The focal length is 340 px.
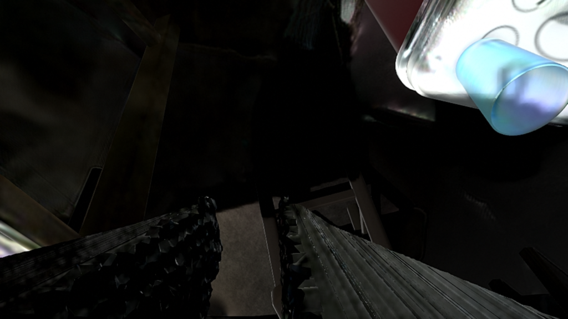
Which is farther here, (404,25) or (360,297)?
(404,25)

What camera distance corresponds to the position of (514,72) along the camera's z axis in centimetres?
29.5

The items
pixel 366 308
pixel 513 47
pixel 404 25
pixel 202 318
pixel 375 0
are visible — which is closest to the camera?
pixel 366 308

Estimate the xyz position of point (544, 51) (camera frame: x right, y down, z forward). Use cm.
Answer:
(28.5, -11.9, 37.6)

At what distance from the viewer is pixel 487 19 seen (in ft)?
1.142

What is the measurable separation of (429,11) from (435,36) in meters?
0.029

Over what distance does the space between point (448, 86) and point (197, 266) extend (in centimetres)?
39.8

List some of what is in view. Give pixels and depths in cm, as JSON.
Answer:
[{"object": "light blue plastic cup", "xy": [486, 71], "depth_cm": 32.3}]

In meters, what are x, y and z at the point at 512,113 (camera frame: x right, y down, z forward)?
(0.232, -0.047, 0.350)

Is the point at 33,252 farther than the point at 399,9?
No

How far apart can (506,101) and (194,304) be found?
1.298ft

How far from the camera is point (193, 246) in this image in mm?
69

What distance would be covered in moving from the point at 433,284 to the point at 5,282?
39mm

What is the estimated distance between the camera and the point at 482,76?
326 millimetres

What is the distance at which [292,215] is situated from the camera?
0.207ft

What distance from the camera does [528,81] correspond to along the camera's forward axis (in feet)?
1.145

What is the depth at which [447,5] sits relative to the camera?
0.353 metres

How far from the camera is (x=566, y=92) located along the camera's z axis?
311 millimetres
